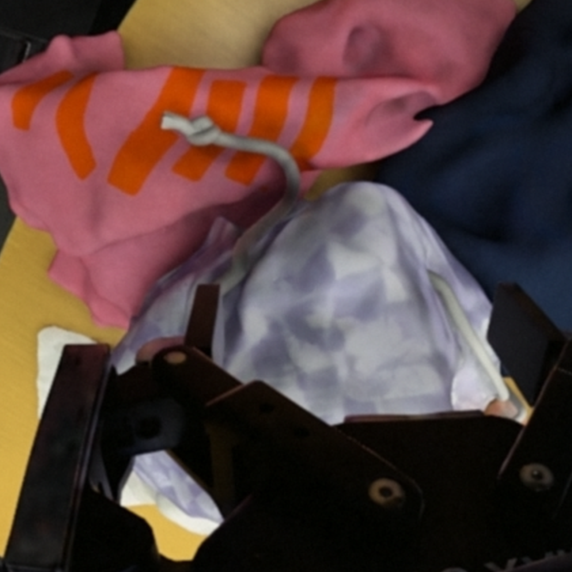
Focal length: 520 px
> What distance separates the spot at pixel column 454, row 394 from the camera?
Around 263 mm.
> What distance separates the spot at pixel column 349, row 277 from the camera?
Around 162 mm.
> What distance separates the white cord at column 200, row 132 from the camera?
Around 199 mm.
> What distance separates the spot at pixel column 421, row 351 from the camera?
Around 183 mm.
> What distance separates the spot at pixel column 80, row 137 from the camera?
Around 192 mm.
